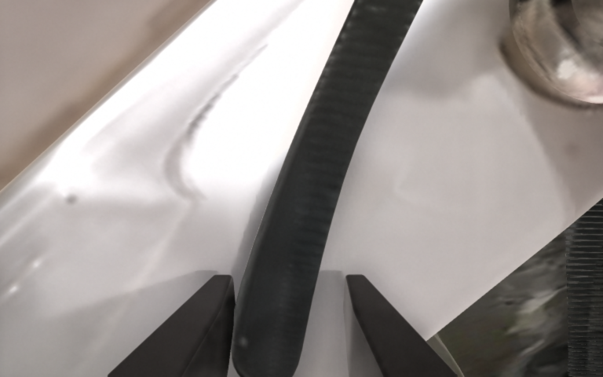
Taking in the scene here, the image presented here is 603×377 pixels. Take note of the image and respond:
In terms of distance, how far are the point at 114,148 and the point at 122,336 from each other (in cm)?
4.5

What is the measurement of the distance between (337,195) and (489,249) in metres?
0.039

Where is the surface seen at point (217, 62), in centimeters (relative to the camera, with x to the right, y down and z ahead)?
(-1.9, -2.9, 9.5)

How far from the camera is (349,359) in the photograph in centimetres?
8.3

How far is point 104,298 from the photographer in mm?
98

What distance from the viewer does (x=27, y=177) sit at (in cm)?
9.7

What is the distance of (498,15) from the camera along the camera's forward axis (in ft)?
0.309

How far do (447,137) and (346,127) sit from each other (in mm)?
25

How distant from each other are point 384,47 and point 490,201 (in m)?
0.043

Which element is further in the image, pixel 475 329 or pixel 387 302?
pixel 475 329

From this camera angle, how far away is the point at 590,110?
9.6 centimetres

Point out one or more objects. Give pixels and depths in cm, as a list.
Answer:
- long slim black utensil [290,255]: 9.1 cm
- long black comb [589,355]: 17.8 cm

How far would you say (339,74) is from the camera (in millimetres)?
89

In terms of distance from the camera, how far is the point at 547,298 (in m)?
0.187

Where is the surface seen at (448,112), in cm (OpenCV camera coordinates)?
(3.4, -1.8, 9.6)

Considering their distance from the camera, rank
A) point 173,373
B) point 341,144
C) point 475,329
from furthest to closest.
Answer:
point 475,329
point 341,144
point 173,373

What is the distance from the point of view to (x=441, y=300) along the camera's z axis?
0.098m

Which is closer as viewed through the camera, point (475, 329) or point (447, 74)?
point (447, 74)
